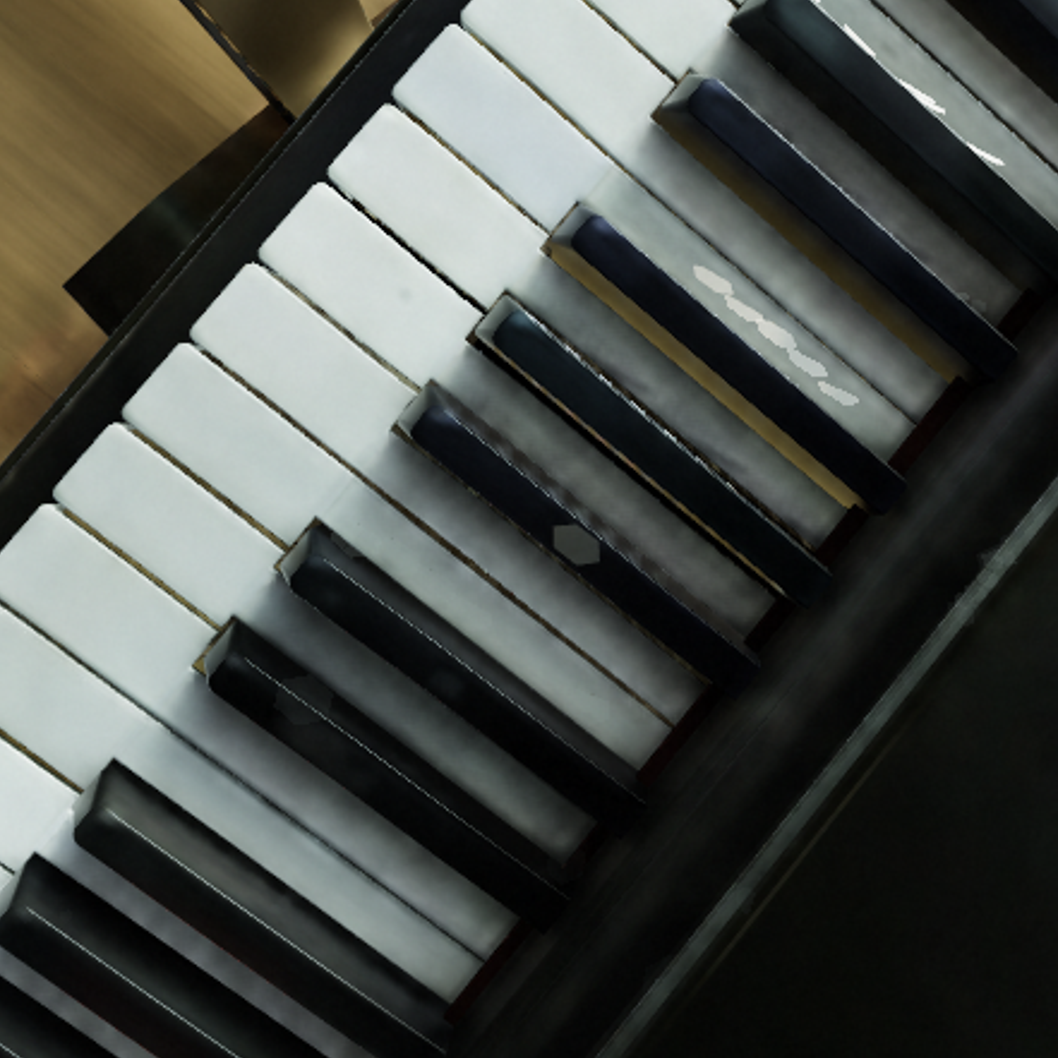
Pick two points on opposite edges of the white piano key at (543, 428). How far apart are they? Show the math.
True span ≈ 14.6 cm
Opposite edges: (285, 216), (766, 611)
Span in pixels = √((766 − 285)² + (611 − 216)²) = 622 px
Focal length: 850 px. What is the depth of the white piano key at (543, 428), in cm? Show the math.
Distance = focal length × true span ÷ span in pixels = 850 × 14.6 ÷ 622 = 20.0 cm
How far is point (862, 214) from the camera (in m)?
0.194
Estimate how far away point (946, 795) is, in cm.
12.4
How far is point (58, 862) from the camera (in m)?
0.192
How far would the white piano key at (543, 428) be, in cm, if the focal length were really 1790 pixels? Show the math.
Distance = focal length × true span ÷ span in pixels = 1790 × 14.6 ÷ 622 = 42.0 cm
